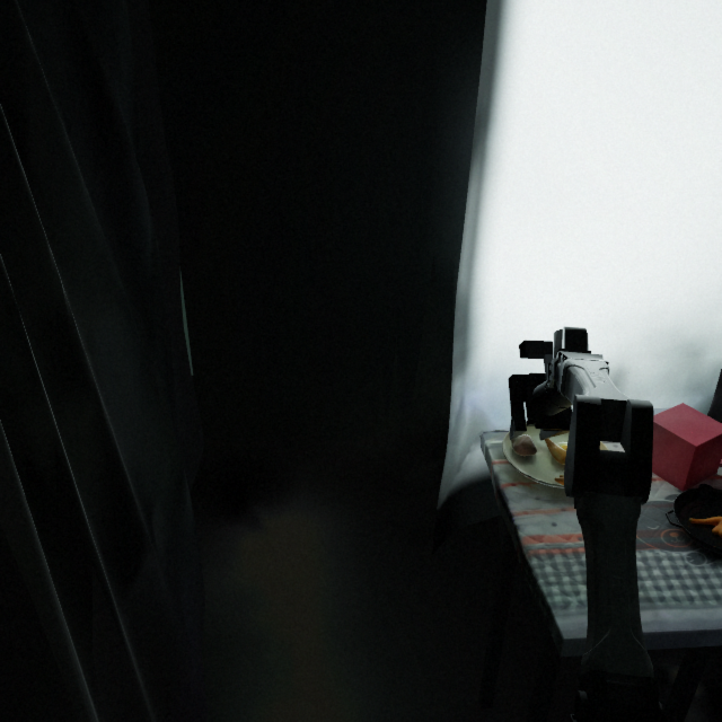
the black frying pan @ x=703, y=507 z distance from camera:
119 centimeters
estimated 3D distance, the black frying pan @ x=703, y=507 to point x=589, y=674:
58 centimeters
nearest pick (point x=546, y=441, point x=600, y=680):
point x=600, y=680
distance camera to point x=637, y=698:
71 centimeters
